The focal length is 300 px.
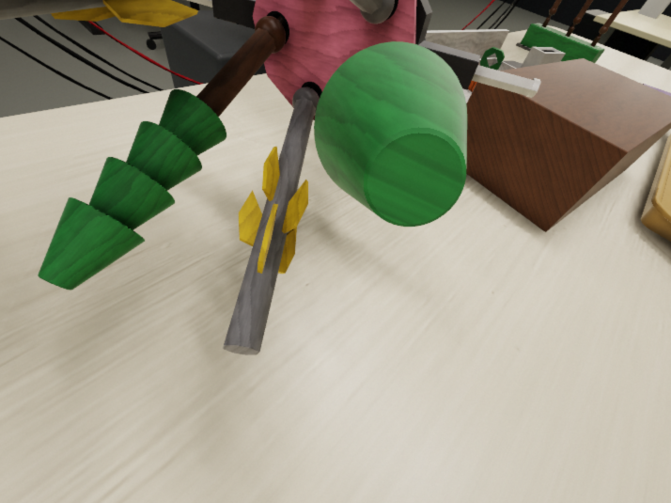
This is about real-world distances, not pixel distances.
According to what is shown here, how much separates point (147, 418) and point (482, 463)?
5.98 inches

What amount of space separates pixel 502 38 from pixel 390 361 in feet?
1.548

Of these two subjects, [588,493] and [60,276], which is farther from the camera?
[588,493]

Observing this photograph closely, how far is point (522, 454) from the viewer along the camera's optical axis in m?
0.142

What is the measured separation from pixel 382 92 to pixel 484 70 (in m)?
0.133

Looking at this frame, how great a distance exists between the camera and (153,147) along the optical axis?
0.101 metres

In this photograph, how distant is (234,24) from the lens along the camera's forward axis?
714 mm

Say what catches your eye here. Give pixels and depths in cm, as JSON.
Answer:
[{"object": "fir stem", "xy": [370, 114], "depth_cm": 2.9}, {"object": "dead stem", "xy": [253, 296], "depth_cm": 8.9}]

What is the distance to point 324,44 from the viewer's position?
137 millimetres

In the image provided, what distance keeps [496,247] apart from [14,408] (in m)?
0.289

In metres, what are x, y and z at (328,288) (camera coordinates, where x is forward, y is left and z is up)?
(0.185, 0.004, -0.023)

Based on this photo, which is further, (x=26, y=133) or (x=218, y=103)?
(x=26, y=133)

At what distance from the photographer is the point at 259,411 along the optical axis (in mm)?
137

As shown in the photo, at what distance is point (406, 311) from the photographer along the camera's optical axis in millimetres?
183

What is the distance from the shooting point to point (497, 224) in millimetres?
253

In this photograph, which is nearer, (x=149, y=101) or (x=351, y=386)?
(x=351, y=386)

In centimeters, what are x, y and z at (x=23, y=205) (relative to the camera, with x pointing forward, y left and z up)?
(18.7, 19.2, 2.8)

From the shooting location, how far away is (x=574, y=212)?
0.933ft
